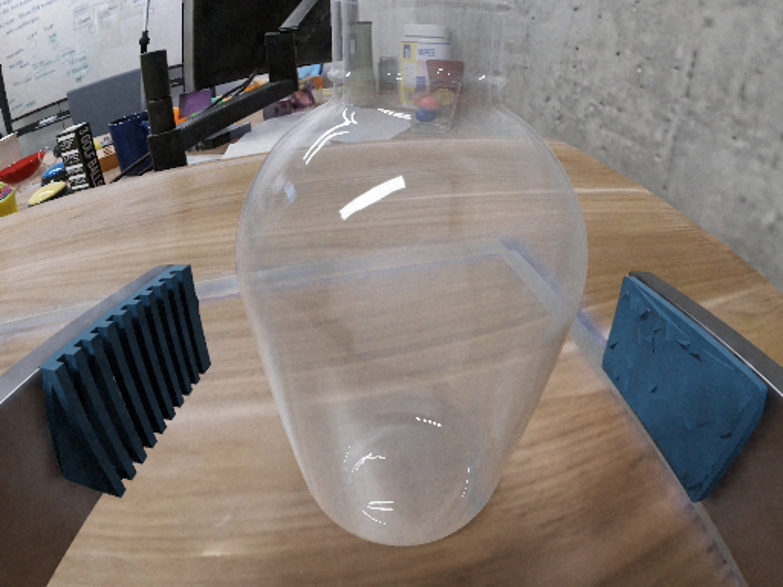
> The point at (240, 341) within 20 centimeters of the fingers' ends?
yes
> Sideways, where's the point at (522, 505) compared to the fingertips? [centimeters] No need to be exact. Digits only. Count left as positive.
-4
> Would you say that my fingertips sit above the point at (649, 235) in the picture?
no
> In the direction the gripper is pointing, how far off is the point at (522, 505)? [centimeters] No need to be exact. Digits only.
1
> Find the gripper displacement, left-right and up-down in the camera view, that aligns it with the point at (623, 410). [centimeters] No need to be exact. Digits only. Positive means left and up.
(-10, -7)
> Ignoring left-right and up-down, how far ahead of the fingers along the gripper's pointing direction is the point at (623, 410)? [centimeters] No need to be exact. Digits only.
5
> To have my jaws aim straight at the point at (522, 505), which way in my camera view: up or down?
down
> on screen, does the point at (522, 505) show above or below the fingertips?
below
